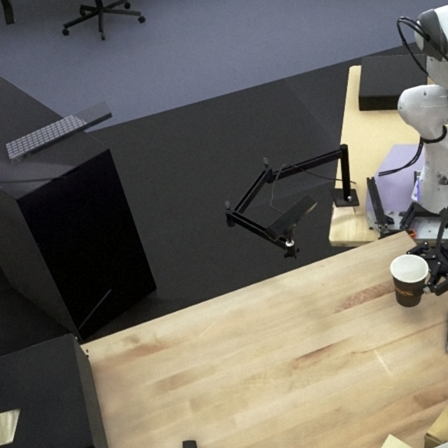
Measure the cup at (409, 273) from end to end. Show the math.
True span: about 12.5 cm
Endpoints: (406, 254), (416, 304)
Span in the image = sqrt((416 - 406)^2 + (304 - 254)^2) = 51 px
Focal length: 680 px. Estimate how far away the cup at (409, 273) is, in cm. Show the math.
Distance from the camera = focal length * true span / span in the image = 680 * 12.5 / 51 = 166.7 cm
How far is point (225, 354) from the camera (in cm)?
161.5
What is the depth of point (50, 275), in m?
2.60
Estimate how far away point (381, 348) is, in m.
1.59
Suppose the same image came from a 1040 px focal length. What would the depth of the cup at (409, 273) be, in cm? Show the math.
Distance from the camera = focal length * true span / span in the image = 1040 * 12.5 / 51 = 254.9 cm
